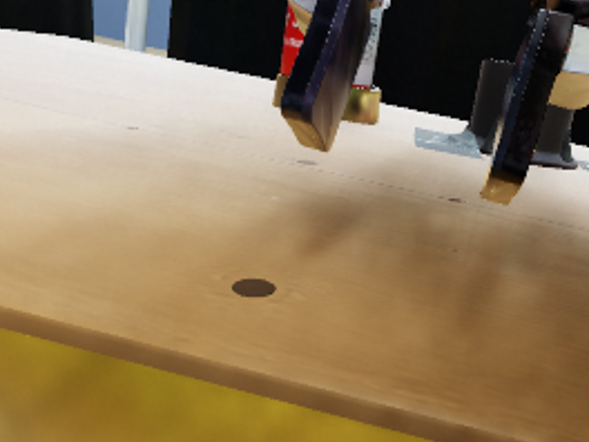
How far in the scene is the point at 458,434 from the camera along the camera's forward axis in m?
0.07

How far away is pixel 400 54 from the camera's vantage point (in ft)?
2.80

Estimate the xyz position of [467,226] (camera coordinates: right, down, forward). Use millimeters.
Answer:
(62, 2, 169)

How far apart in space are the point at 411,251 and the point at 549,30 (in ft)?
0.23

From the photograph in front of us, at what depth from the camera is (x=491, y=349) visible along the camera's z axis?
0.09m

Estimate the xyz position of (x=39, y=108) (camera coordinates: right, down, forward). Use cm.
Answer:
(-10.4, -5.0, 26.8)

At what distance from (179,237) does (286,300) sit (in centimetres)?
3.8

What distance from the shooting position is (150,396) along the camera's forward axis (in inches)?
3.61

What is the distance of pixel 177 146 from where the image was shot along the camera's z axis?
231 mm

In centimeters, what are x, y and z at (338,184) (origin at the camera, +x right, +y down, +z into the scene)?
(2.1, -1.5, 20.4)

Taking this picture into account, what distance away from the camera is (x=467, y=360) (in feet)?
0.29

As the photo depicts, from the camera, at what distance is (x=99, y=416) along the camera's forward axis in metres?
0.10

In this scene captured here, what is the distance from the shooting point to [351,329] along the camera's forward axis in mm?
96

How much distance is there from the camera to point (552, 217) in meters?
0.20
